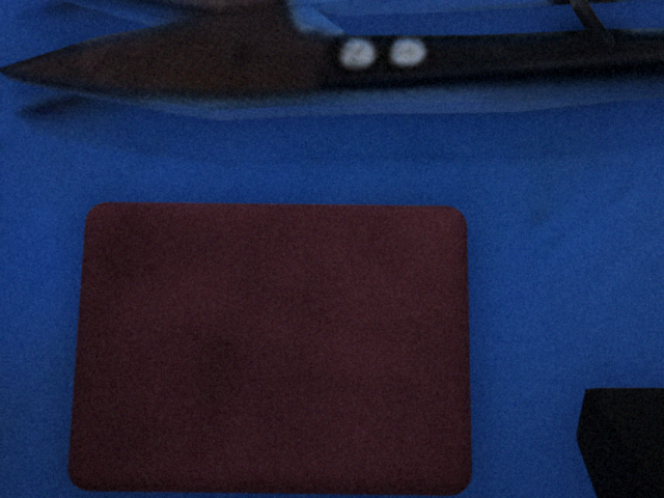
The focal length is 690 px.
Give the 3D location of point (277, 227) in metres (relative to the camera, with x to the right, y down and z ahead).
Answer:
(-0.007, -0.003, 0.091)

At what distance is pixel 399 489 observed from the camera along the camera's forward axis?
8.7 centimetres

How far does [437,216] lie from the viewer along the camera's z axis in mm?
92

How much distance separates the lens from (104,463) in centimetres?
8.7

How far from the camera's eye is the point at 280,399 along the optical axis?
88 mm

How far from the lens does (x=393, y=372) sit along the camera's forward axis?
88 mm

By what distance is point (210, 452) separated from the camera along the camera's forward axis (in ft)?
0.28

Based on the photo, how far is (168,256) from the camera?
91 millimetres

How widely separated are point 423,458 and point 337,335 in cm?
1.9

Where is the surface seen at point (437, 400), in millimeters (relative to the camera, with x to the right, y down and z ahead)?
(13, 19, 88)

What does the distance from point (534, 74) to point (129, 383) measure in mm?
72

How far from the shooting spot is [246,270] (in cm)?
9.1

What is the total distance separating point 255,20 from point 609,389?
0.07 metres
